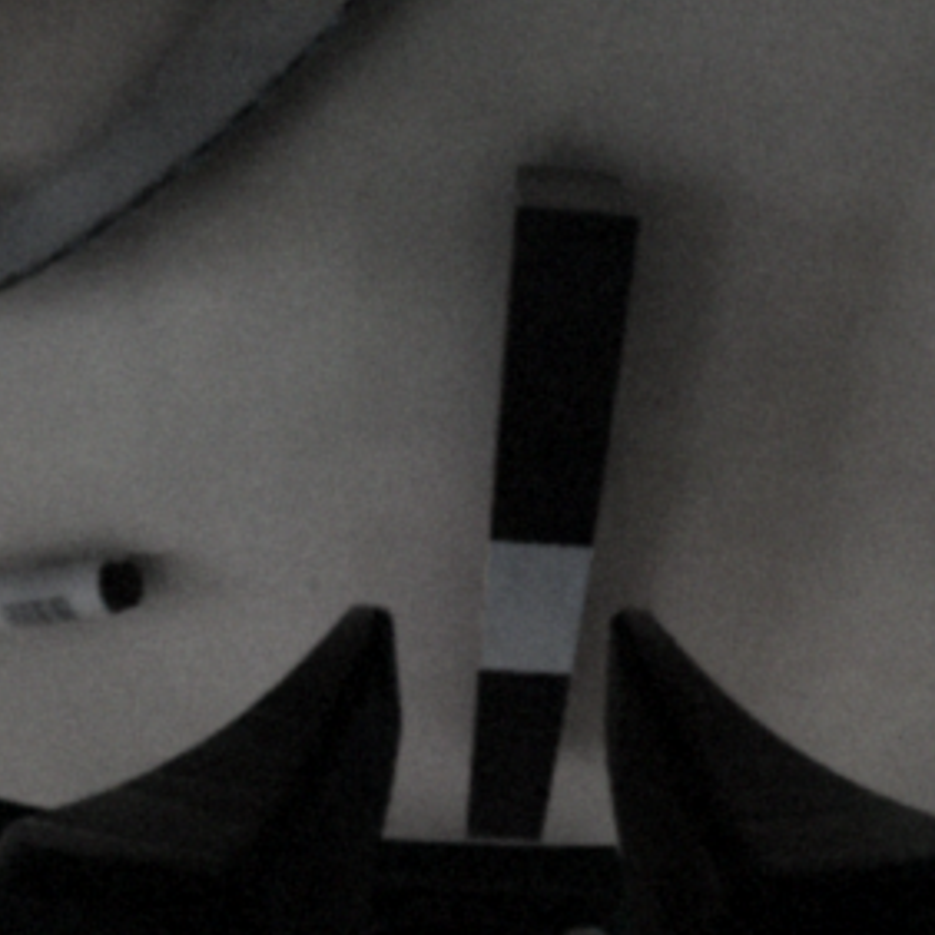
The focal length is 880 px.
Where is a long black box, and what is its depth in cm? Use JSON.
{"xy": [571, 230], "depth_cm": 12.0}
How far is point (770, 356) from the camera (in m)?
0.16
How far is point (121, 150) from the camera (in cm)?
13.1
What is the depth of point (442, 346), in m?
0.16
